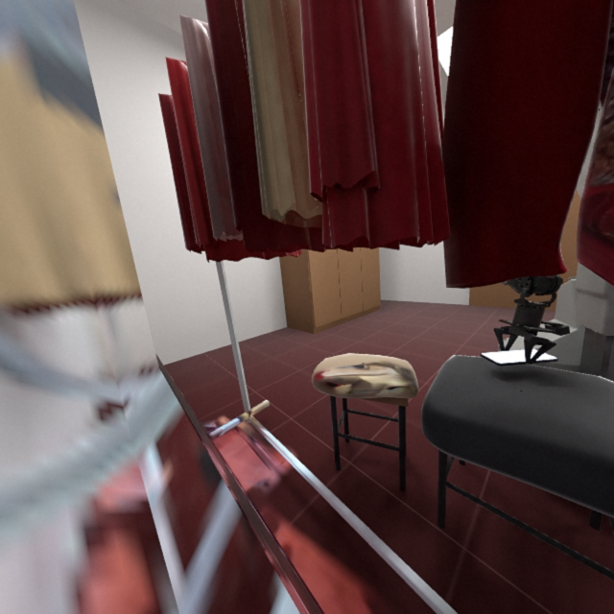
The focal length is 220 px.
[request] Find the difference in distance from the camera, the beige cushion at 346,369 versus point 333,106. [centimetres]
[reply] Approximately 53.3 cm.
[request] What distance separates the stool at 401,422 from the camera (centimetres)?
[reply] Approximately 73.4 cm.
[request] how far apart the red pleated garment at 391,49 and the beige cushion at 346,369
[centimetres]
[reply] Approximately 74.5 cm.
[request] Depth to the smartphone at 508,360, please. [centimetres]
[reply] Approximately 62.3 cm.
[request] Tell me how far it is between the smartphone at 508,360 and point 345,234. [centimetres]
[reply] Approximately 66.5 cm.
